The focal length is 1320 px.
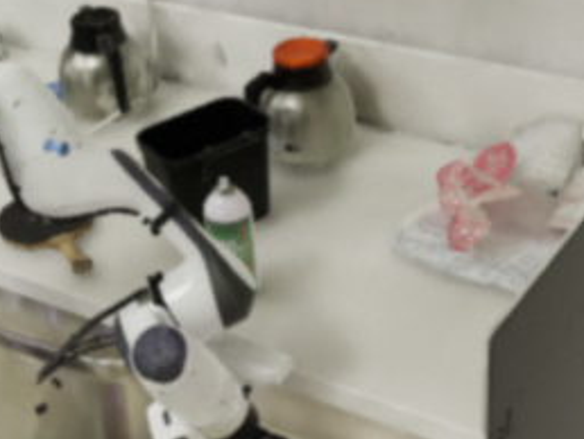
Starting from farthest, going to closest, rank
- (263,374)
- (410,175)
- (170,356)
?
(410,175) → (263,374) → (170,356)

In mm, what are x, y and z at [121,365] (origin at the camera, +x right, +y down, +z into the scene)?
(-249, 213, 1904)

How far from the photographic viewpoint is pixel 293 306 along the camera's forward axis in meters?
1.86

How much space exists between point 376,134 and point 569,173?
36.0 cm

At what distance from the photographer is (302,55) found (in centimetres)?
212.2

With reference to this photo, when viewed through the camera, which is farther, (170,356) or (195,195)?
(195,195)

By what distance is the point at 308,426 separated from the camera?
180.5 centimetres

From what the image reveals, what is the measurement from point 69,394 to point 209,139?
0.47m

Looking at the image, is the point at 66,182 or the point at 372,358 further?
the point at 372,358

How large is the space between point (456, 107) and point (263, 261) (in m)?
0.44

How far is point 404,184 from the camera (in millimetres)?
2111

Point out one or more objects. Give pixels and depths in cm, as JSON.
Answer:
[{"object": "plastic bag", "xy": [490, 216], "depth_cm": 184.9}]

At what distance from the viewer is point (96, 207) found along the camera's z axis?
155.7 centimetres

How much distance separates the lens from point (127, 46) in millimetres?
2334

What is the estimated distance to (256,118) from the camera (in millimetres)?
2014

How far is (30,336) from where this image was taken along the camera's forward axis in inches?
81.04

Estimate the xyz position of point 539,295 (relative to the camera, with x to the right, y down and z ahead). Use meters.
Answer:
(0.303, 0.094, 1.640)

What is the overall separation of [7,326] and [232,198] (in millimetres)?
513
